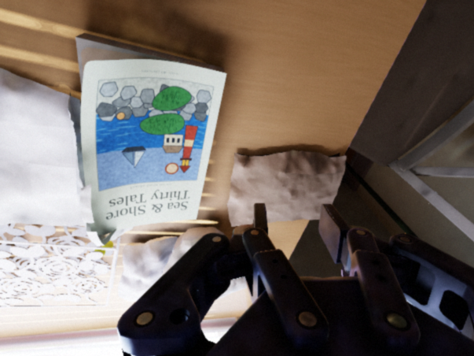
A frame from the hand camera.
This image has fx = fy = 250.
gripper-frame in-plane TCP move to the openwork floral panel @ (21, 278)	0.333 meters to the left; 0.150 meters down.
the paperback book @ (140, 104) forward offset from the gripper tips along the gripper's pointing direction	0.081 meters.
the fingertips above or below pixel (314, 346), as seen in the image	Above.
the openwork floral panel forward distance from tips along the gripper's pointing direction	0.118 meters.
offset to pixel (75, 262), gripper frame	0.264 meters to the left; 0.133 meters down; 0.128 meters forward.
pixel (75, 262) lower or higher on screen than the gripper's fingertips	Lower.
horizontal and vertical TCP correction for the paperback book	0.126 meters to the left; 0.070 meters up.
